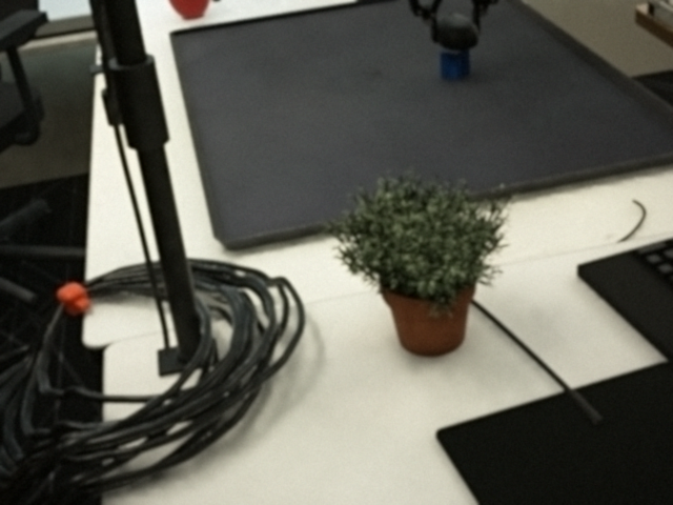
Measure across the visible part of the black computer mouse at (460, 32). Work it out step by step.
Real size ≈ 5.6 cm
Edge pixels: (438, 32), (478, 32)
Size in the image = 478 - 438 = 40 px
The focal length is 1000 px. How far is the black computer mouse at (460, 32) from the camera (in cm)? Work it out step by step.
Depth = focal length · real size / size in the image = 1000 · 5.6 / 40 = 140.0 cm
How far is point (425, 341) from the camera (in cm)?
88.8
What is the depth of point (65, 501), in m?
1.89
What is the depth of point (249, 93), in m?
1.51
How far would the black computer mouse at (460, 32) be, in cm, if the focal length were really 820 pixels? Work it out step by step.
Depth = focal length · real size / size in the image = 820 · 5.6 / 40 = 114.8 cm
